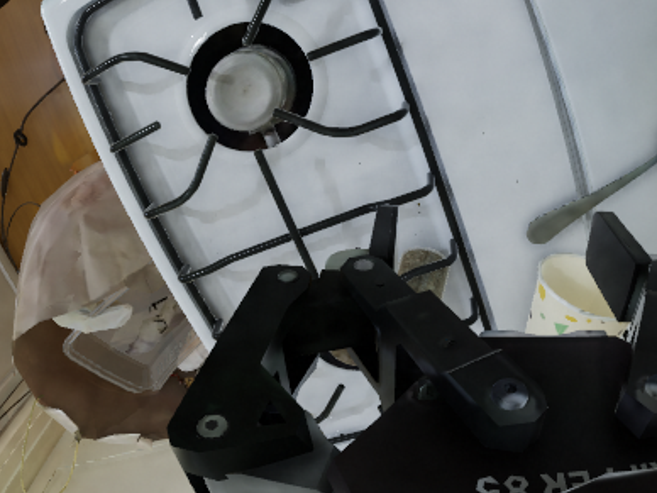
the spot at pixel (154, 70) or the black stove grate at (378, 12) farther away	the spot at pixel (154, 70)
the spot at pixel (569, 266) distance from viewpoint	373 mm
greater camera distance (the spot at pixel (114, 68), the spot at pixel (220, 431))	the spot at pixel (114, 68)
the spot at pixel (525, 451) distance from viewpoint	69 mm
